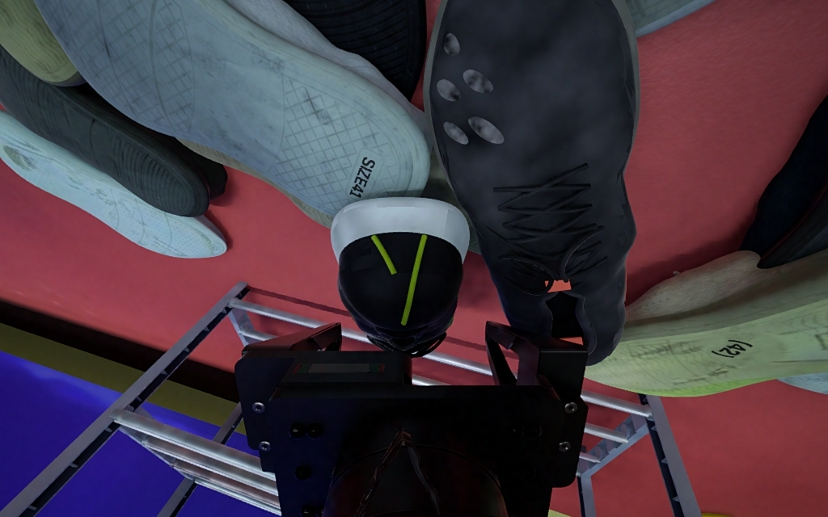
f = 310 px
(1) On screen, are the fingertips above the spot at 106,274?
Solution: No.
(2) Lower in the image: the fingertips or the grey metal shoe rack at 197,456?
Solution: In the image, the grey metal shoe rack at 197,456 appears lower than the fingertips.
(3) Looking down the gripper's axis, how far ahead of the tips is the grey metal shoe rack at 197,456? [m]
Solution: The grey metal shoe rack at 197,456 is 0.08 m ahead.
